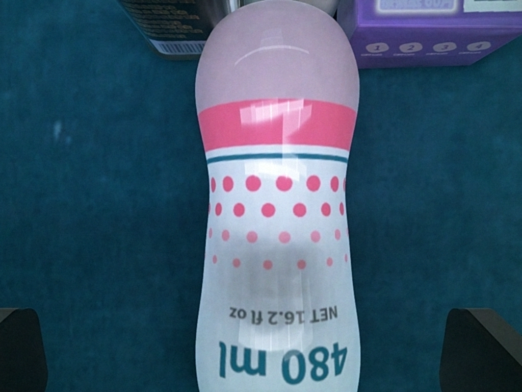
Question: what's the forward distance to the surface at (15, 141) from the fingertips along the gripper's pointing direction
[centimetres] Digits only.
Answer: 12.0

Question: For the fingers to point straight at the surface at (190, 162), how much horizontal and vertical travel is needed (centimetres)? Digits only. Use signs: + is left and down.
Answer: [+3.2, -1.8]

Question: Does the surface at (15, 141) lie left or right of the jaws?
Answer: left

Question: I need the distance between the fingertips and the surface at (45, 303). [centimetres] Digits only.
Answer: 15.4

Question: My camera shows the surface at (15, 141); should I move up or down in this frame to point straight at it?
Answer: up

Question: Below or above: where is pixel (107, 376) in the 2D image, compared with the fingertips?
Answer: below

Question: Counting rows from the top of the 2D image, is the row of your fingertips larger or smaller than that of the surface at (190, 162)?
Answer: larger

